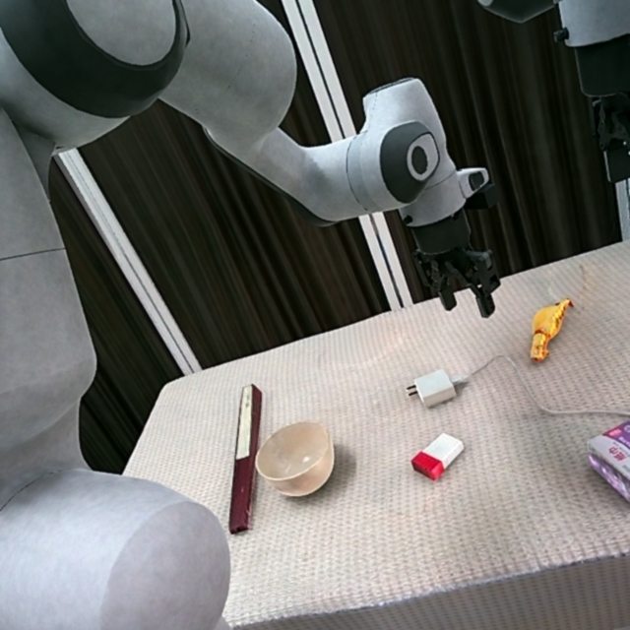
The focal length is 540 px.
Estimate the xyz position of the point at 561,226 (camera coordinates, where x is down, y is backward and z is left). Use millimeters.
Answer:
(-224, -1377, -626)

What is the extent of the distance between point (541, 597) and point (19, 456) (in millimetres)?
558

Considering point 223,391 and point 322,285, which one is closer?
point 223,391

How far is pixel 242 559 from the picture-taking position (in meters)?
0.735

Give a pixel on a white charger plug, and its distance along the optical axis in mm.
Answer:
(435, 383), 851 mm

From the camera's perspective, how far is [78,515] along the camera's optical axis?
0.977ft

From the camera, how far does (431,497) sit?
706mm

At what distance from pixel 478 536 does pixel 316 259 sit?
824mm

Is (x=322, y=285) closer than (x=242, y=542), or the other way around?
(x=242, y=542)

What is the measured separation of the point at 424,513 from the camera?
690 mm

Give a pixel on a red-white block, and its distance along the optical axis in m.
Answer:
(444, 450), 0.744 m

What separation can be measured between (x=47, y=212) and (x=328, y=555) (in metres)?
0.548

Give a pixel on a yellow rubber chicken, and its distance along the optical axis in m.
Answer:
[549, 317], 0.870 m

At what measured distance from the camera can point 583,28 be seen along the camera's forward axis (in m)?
0.466

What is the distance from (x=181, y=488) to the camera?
2.978 feet

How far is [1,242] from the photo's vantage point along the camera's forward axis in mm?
287

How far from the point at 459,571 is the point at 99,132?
0.567m

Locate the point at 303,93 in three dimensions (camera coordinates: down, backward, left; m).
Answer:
(-0.467, -1.141, 0.024)

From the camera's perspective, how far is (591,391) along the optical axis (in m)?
0.758

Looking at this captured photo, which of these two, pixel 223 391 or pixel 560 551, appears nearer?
pixel 560 551

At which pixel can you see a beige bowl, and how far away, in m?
(290, 448), 0.849 m
